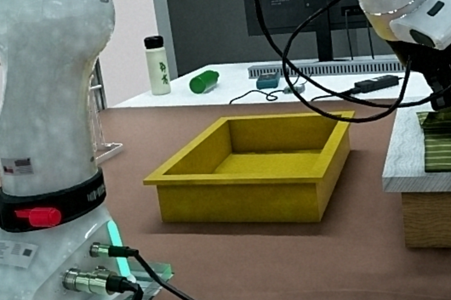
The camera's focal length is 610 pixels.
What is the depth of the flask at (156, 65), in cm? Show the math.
Real size ≈ 19.9 cm
Edge pixels: (152, 35), (161, 94)
Size in the image = √((161 - 152)² + (94 - 35)²) = 60 px
Depth = focal length × real size / size in the image = 610 × 19.9 / 60 = 202.3 cm
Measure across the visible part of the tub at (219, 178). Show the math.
Real size ≈ 31.6 cm
Edge pixels: (158, 167), (342, 167)
Size in the image = 342 - 158 = 184 px
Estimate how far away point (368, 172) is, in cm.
107.2
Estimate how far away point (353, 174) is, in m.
1.072
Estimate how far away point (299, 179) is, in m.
0.871
